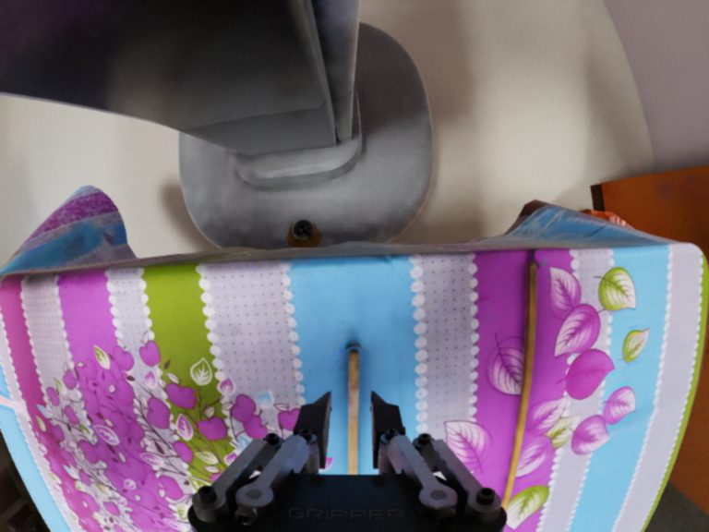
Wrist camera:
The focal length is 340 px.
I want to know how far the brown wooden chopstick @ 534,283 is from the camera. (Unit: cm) Maybe 19.8 cm.
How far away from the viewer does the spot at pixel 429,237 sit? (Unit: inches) 35.6 in, roughly.
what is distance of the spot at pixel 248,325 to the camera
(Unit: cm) About 20.6 cm from the camera.
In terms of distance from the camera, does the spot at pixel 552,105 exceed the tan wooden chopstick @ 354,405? yes
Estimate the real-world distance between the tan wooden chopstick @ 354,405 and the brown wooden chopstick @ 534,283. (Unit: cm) Looks like 13.7 cm.
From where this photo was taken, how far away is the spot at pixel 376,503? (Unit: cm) The spot at pixel 376,503 sits about 8.5 cm away.
